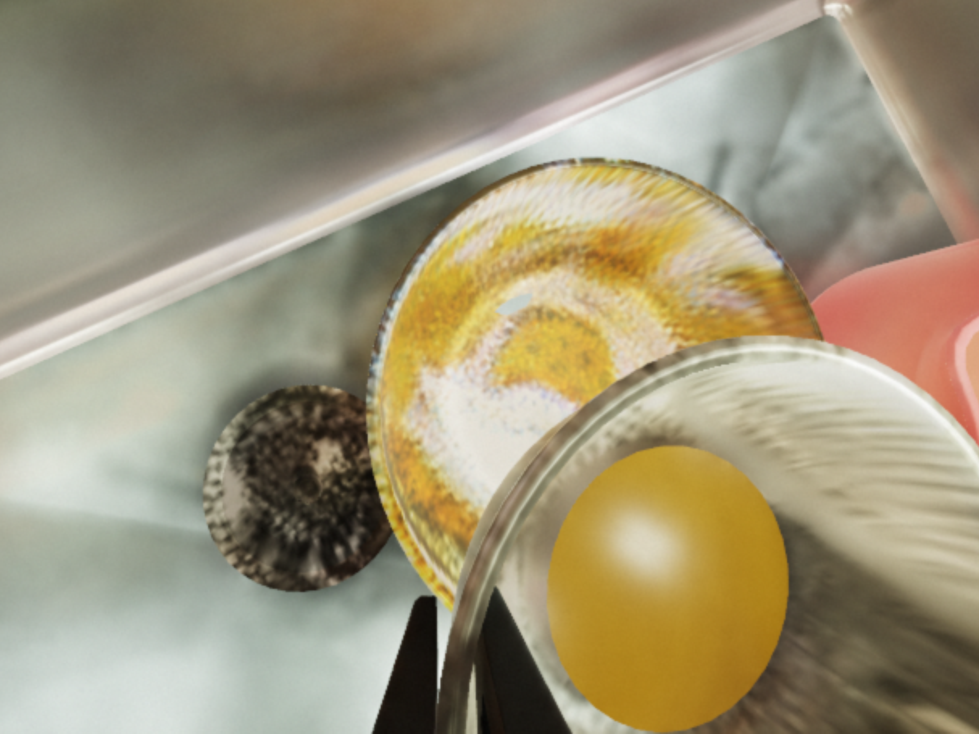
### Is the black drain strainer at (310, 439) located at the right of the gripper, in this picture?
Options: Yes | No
No

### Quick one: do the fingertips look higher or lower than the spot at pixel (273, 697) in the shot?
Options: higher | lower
higher

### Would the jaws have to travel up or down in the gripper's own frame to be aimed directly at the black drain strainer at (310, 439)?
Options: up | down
down

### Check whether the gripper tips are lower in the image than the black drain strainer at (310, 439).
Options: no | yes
yes

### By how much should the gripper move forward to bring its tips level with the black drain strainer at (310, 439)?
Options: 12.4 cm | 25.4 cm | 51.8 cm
12.4 cm

